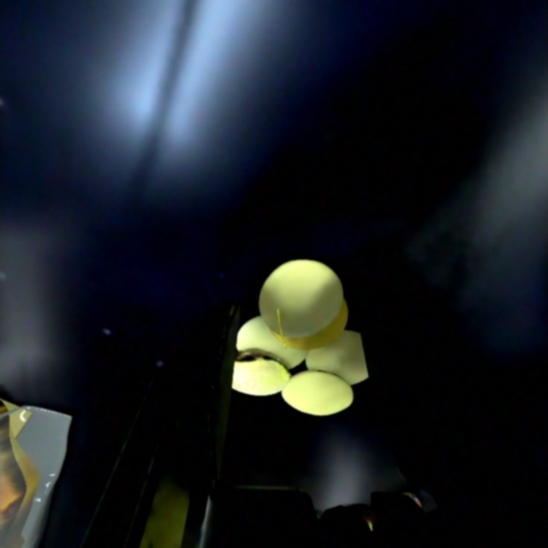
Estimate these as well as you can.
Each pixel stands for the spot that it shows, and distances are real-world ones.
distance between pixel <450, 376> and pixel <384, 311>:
3.3 centimeters
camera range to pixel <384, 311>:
9.4 centimeters
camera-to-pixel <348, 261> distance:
11.7 centimeters
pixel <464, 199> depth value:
10.4 centimeters
